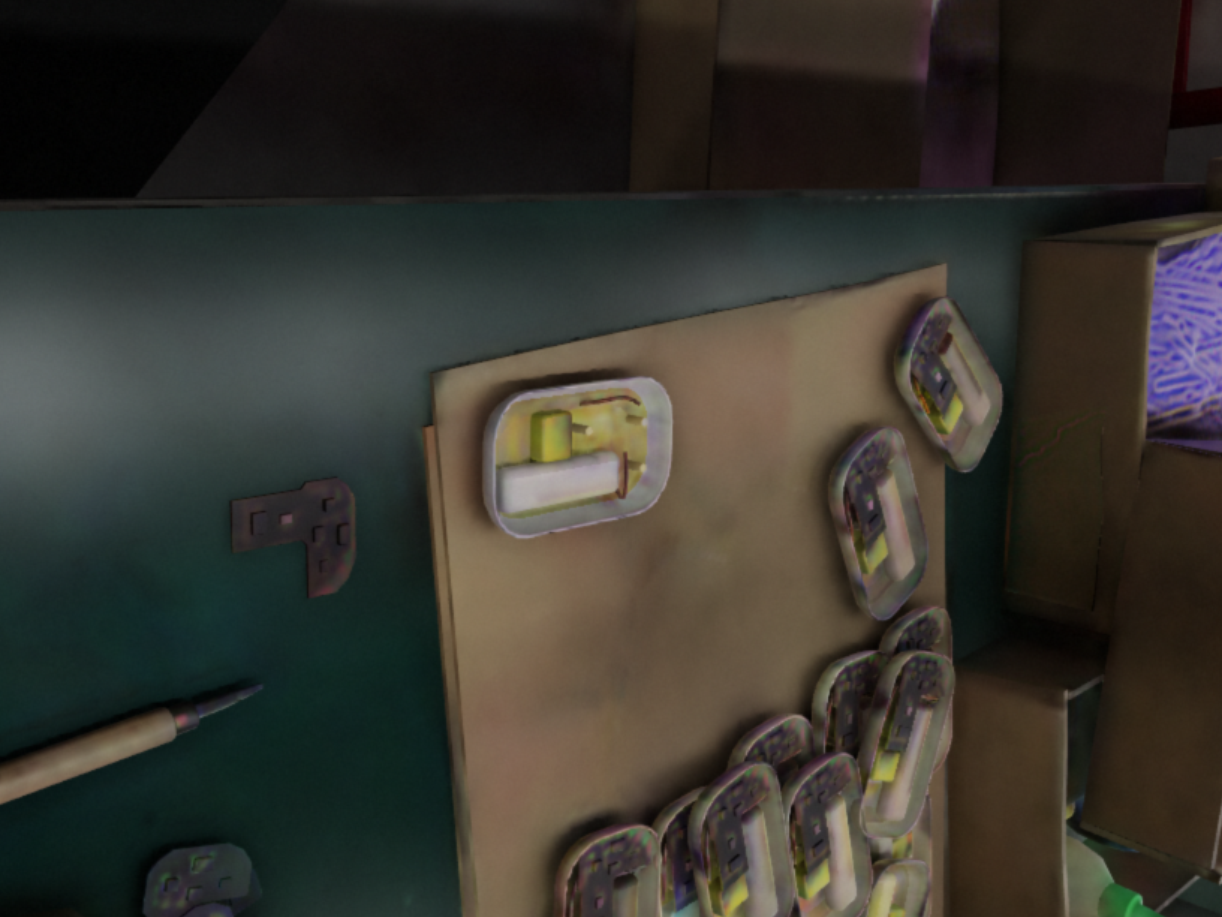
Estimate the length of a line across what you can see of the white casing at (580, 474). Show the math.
Real size ≈ 5.1 cm
Opposite edges: (568, 385), (587, 525)
Apparent size = √((587 − 568)² + (525 − 385)²) = 141 px
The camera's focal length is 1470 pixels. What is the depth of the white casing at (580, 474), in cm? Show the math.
Distance = focal length × real size ÷ apparent size = 1470 × 5.1 ÷ 141 = 53.2 cm
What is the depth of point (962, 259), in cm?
67.9
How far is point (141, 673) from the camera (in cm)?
43.8
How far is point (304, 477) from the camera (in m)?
0.464
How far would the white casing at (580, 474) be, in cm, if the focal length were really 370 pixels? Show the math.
Distance = focal length × real size ÷ apparent size = 370 × 5.1 ÷ 141 = 13.4 cm
